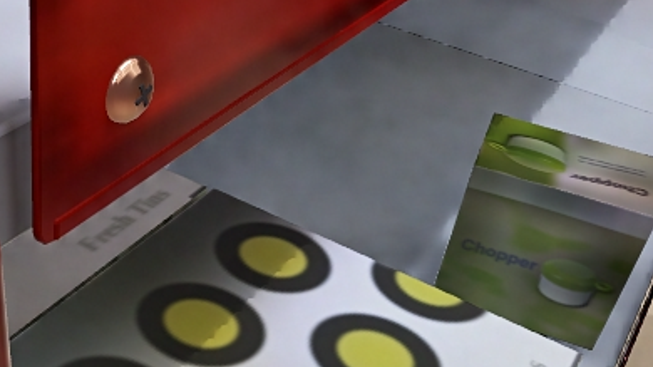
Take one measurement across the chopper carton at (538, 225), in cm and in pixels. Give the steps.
True size: about 11.1 cm
Opposite edges: (462, 200), (637, 258)
Size in pixels = sqrt((637 - 462)^2 + (258 - 200)^2) = 184 px
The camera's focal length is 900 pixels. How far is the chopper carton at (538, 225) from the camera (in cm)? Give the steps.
Distance = focal length * true size / size in pixels = 900 * 11.1 / 184 = 54.3 cm
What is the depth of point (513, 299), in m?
0.609
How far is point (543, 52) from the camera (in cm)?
99.6
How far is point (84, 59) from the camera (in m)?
0.121
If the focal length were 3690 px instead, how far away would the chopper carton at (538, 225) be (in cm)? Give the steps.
Distance = focal length * true size / size in pixels = 3690 * 11.1 / 184 = 222.6 cm
